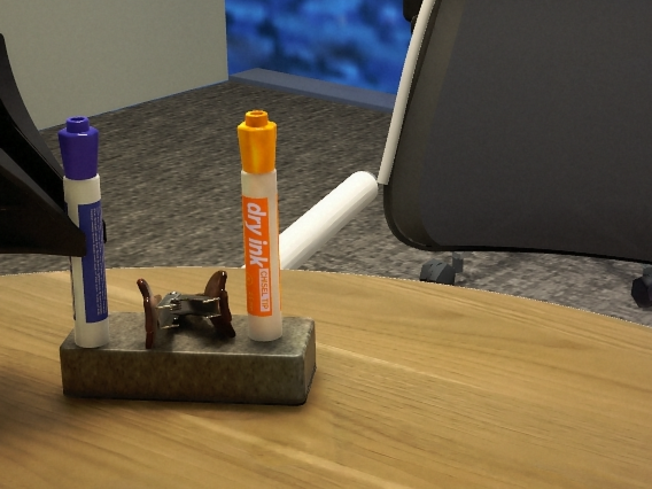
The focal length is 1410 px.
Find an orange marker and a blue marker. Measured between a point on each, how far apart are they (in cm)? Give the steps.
Orange marker: at (256, 225), depth: about 70.6 cm
Blue marker: at (85, 304), depth: about 71.3 cm
Offset in the image plane: about 9.6 cm
Depth offset = 71.3 - 70.6 = 0.7 cm
Straight-line distance = sqrt(offset in the image plane^2 + depth offset^2) = sqrt(9.6^2 + 0.7^2) = 9.6 cm
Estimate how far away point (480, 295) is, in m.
0.853
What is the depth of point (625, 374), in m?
0.748
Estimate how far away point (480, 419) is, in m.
0.701
